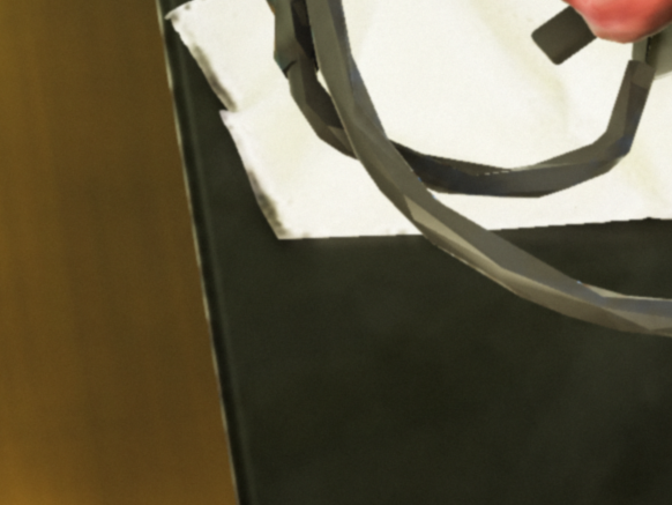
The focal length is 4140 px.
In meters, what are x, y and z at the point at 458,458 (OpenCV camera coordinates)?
(0.025, 0.042, 0.847)

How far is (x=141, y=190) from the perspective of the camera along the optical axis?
1.724 meters

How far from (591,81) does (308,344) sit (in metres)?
0.088

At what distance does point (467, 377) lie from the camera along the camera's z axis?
0.859m

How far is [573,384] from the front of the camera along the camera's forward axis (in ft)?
2.815

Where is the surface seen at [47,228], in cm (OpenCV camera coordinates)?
(-11.9, -1.0, 171.2)

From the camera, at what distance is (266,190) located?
88.6 cm

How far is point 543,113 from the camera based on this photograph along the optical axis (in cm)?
88.7

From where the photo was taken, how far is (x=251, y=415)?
0.853 m

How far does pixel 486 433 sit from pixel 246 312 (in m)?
0.058

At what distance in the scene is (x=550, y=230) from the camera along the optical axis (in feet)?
2.894

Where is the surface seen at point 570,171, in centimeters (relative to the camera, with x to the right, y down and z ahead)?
(3.7, -1.3, 65.7)

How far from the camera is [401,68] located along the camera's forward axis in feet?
2.944

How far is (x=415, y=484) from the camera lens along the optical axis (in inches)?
33.18
